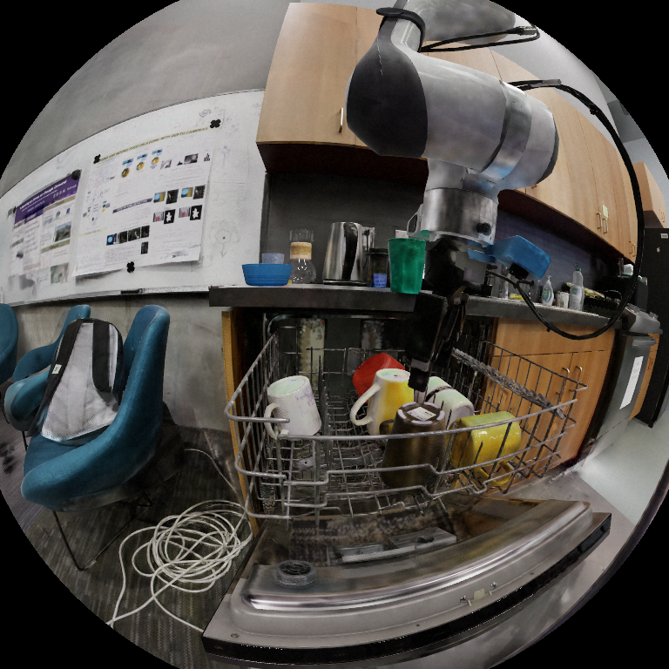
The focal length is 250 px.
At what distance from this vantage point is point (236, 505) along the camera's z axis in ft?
2.686

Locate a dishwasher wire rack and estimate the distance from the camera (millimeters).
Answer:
(318, 461), 217 millimeters

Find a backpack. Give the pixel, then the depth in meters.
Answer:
(81,395), 0.523 meters

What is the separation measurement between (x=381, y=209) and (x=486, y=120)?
1.036 m

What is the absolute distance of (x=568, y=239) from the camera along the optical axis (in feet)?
3.852

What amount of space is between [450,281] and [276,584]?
15.09 inches

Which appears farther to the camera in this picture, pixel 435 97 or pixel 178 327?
pixel 178 327

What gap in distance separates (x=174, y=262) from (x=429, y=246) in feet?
4.336

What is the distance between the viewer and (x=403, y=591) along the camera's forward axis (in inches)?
6.39

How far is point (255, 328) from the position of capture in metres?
0.567

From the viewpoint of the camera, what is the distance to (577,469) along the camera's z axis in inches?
32.63

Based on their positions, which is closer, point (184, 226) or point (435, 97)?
point (435, 97)

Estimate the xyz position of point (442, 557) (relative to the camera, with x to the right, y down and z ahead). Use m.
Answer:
(0.142, 0.293, 0.219)

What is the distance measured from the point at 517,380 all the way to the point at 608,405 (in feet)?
2.711

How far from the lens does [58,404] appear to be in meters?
0.455

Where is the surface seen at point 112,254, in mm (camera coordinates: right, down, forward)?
(-1317, -474, 1050)

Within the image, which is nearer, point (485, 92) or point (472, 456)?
point (485, 92)

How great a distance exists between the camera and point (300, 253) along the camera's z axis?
943 millimetres

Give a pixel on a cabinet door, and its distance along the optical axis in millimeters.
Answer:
[292, 115], 650 millimeters

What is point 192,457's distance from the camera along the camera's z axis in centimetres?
107.0

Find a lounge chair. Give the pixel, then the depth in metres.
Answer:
[134,457], 0.419 metres
